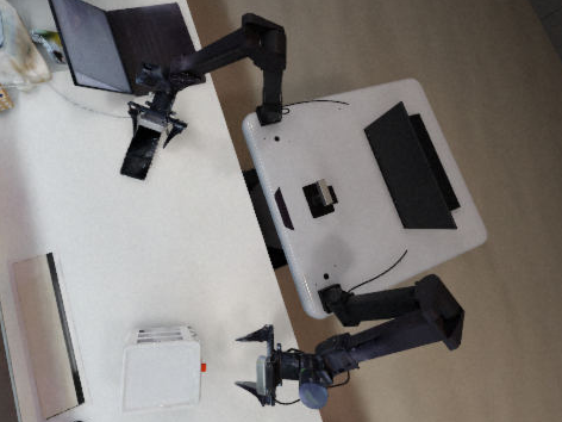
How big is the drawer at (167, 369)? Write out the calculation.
True size ~ 18.7 cm
Edges: (121, 372), (205, 368)
Size in the image = sqrt((205 - 121)**2 + (372 - 368)**2) = 84 px
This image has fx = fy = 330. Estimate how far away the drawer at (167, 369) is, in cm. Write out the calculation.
Depth = focal length * true size / size in the image = 330 * 18.7 / 84 = 73.5 cm
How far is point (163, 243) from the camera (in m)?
0.933
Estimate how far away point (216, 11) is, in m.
2.063
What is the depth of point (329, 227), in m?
1.070
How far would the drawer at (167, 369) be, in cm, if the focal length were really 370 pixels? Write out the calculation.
Depth = focal length * true size / size in the image = 370 * 18.7 / 84 = 82.4 cm
